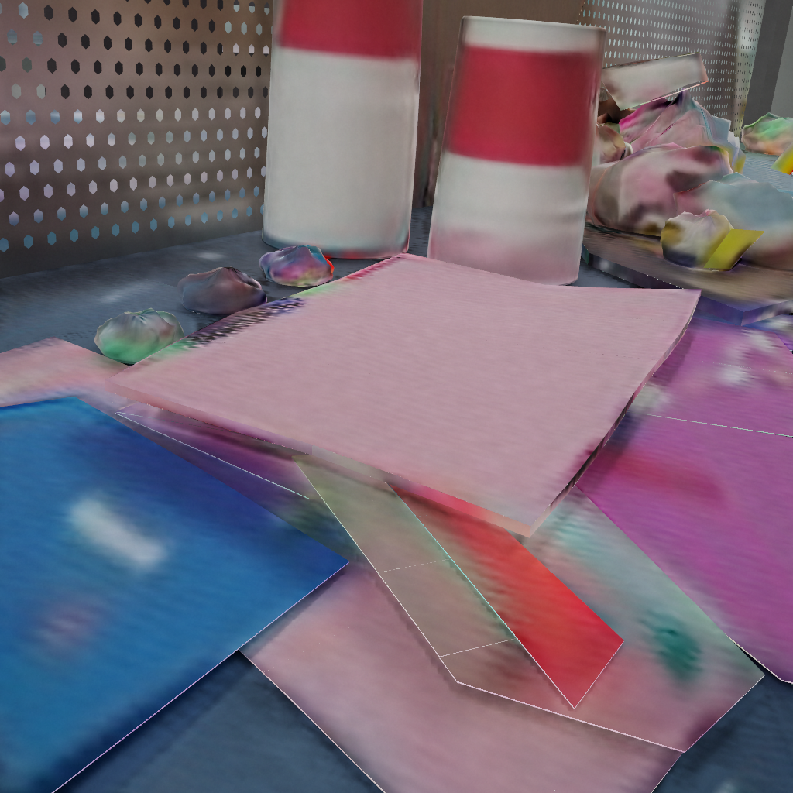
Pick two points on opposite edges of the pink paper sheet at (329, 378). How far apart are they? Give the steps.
Actual size ≈ 12.6 cm
Edge pixels: (148, 356), (624, 414)
Size in pixels = √((624 − 148)² + (414 − 356)²) = 480 px
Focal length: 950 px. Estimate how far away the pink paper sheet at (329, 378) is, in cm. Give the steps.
Distance from the camera = focal length × actual size ÷ size in pixels = 950 × 12.6 ÷ 480 = 24.9 cm
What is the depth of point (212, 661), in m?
0.151
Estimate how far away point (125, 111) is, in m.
0.406
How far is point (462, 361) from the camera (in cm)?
28.0
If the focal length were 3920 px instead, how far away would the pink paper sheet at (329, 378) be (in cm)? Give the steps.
Distance from the camera = focal length × actual size ÷ size in pixels = 3920 × 12.6 ÷ 480 = 102.9 cm
